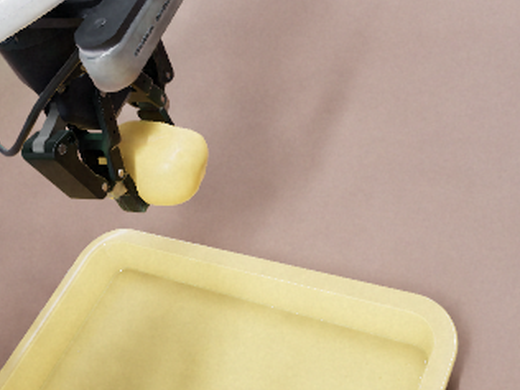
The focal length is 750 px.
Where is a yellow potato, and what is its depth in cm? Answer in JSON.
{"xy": [165, 176], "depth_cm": 50.4}
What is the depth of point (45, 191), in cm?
78.9
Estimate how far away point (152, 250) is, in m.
0.623
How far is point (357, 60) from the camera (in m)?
0.735
